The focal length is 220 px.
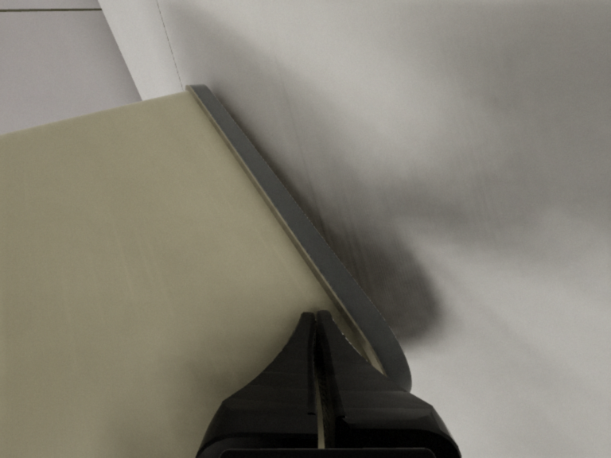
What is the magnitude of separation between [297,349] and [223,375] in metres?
0.05

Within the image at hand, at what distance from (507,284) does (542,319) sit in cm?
1.7

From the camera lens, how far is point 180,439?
0.09 m

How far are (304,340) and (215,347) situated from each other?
5.4 centimetres

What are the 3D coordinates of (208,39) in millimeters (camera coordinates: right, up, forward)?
(-91, 178, 210)

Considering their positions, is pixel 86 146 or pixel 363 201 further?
pixel 86 146

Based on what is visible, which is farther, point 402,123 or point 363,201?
point 363,201

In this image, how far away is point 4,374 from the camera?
0.10 m

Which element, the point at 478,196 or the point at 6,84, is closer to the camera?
the point at 478,196

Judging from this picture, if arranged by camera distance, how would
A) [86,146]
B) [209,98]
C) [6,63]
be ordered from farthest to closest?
1. [6,63]
2. [209,98]
3. [86,146]

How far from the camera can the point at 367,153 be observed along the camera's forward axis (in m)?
0.12

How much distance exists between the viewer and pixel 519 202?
8.1 centimetres

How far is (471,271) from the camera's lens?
0.11 meters

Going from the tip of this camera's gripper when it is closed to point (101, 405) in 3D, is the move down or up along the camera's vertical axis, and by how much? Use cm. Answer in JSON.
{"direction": "down", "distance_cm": 2.6}

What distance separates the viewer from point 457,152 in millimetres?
90

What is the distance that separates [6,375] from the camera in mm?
100

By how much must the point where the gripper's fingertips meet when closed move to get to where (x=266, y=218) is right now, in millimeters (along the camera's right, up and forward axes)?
(-32, 58, 40)

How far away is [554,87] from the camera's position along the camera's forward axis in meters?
0.06

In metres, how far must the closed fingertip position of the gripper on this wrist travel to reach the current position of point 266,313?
0.03

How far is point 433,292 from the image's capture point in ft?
0.43

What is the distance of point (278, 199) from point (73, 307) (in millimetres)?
126

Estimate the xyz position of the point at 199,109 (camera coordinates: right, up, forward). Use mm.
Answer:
(-101, 113, 213)

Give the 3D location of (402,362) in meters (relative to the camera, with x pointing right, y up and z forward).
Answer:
(0.051, -0.070, 0.119)

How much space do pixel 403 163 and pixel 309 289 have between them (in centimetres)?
8.4

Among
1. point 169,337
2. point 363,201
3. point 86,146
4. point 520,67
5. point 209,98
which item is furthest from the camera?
point 209,98

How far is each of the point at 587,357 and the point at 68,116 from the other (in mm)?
1139

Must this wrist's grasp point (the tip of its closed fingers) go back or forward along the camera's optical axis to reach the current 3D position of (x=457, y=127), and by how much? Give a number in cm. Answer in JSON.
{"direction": "back", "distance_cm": 2.8}
